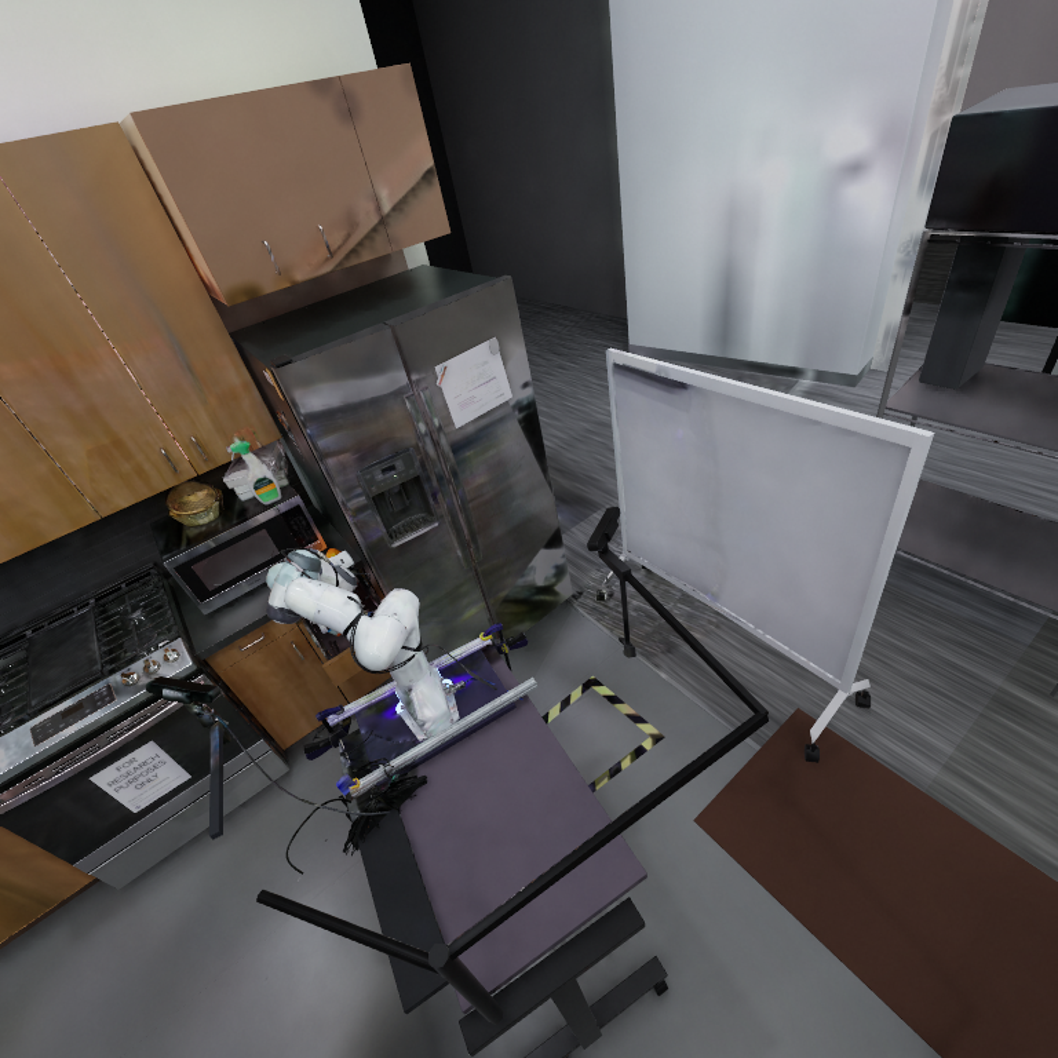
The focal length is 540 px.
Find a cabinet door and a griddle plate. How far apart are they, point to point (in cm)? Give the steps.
Cabinet door: at (208, 412), depth ≈ 204.1 cm
Griddle plate: at (65, 668), depth ≈ 198.7 cm
Gap in the image plane ≈ 106.7 cm
Depth gap = 204.1 - 198.7 = 5.4 cm
Distance = √(gap in the image plane² + depth gap²) = √(106.7² + 5.4²) = 106.8 cm
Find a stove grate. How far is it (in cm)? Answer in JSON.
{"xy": [164, 604], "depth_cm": 219.6}
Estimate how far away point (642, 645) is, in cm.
278.5
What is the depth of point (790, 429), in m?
1.774
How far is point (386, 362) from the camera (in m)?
1.830
